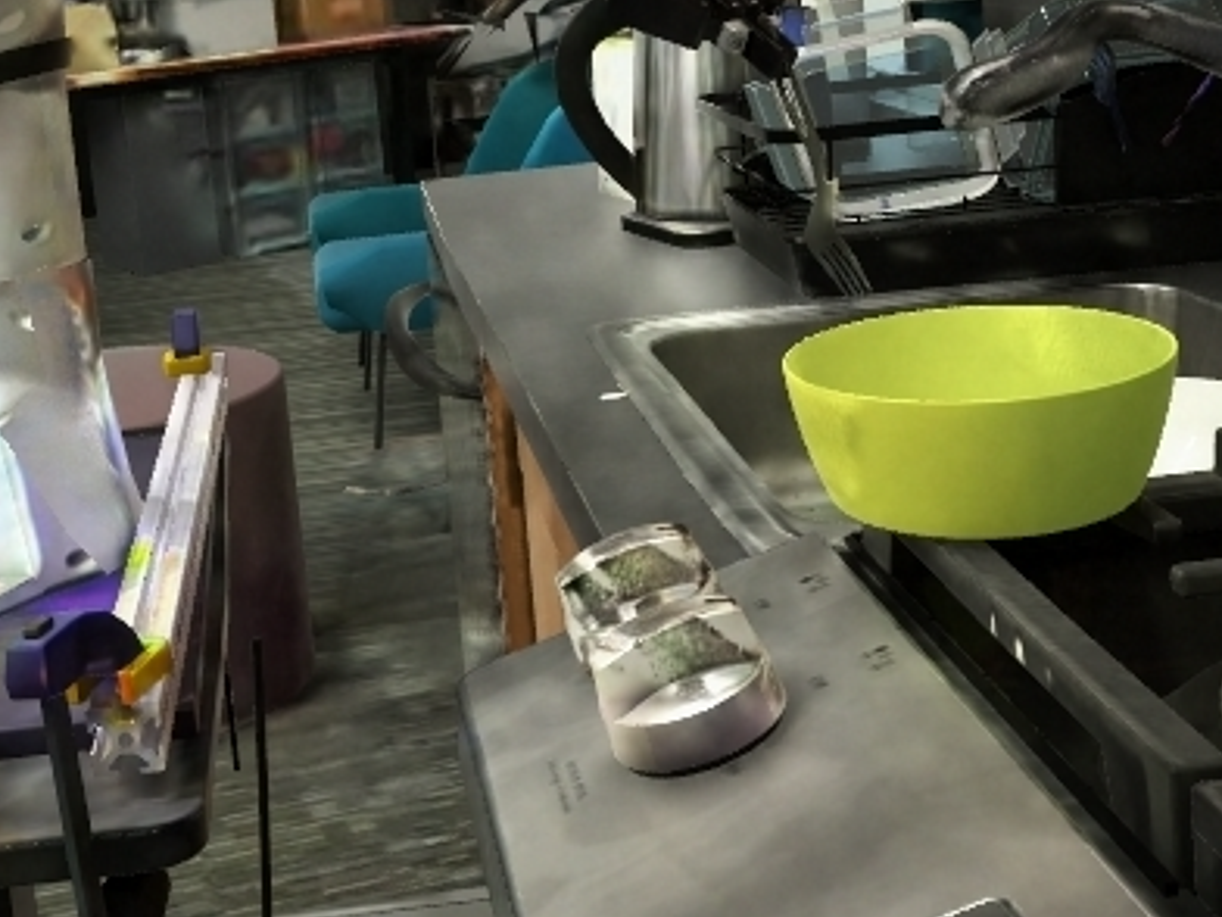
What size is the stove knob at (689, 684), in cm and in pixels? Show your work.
True size ≈ 5.0 cm
Opposite edges: (603, 720), (769, 653)
Size in pixels = √((769 − 603)² + (720 − 653)²) = 179 px
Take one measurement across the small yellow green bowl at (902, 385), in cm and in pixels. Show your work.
True size ≈ 10.6 cm
Opposite edges: (798, 422), (1165, 422)
Size in pixels = 1165 − 798 = 367 px
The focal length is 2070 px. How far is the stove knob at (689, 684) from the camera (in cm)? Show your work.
Depth = focal length × true size ÷ size in pixels = 2070 × 5.0 ÷ 179 = 57.8 cm
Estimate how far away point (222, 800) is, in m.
2.792
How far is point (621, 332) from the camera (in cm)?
142.0
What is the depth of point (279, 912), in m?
2.453
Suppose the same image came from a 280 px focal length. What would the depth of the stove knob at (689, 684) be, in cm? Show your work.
Depth = focal length × true size ÷ size in pixels = 280 × 5.0 ÷ 179 = 7.8 cm
